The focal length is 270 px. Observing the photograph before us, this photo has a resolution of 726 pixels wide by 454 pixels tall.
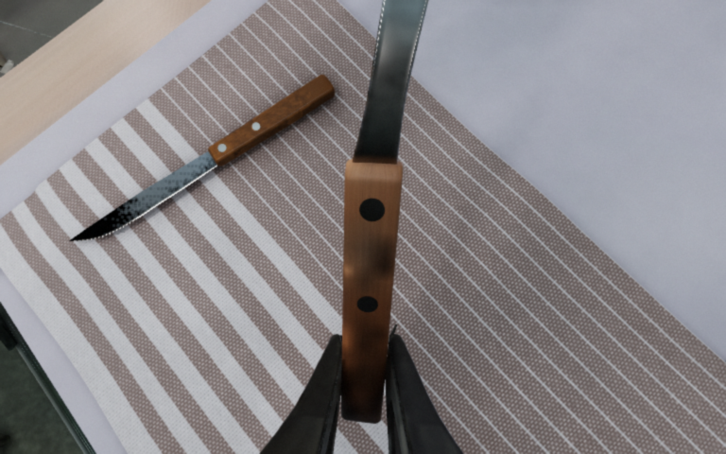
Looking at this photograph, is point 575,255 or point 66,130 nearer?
point 575,255

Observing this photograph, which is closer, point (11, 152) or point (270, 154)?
point (270, 154)

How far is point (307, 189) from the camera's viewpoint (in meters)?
0.19

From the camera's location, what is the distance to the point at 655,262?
0.17 meters

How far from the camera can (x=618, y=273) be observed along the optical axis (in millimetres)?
172

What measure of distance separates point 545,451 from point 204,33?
36.9 centimetres

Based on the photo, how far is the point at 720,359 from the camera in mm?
163

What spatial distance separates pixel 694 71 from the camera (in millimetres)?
194

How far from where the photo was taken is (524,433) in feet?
0.53

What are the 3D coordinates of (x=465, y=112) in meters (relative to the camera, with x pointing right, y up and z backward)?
(0.074, 0.083, -0.195)

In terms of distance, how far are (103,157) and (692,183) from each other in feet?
1.34

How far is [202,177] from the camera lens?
192 millimetres

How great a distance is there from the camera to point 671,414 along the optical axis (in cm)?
15.9

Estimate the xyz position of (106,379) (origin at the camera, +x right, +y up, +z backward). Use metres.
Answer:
(-0.164, -0.097, -0.173)

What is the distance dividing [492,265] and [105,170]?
27.5 cm

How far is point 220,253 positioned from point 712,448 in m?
0.32

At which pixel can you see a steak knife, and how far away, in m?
[147,200], 0.185 m
